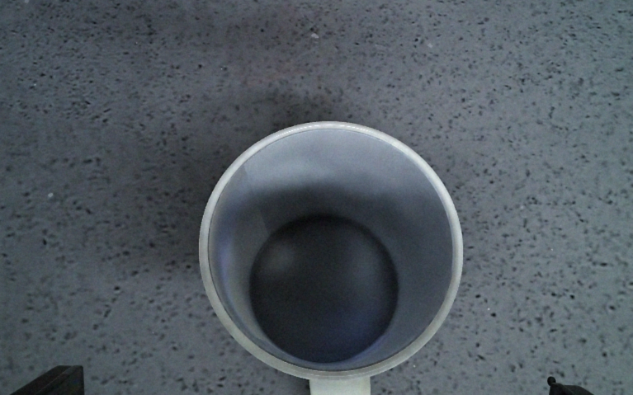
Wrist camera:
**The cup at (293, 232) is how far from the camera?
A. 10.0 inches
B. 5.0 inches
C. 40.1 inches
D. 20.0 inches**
A

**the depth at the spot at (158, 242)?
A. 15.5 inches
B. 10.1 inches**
B

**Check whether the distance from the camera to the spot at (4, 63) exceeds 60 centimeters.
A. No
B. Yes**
A

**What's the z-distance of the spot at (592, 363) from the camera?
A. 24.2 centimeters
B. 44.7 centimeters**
A

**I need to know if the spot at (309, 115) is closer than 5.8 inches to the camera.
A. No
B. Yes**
A

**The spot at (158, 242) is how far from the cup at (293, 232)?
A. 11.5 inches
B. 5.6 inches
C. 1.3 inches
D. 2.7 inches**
D

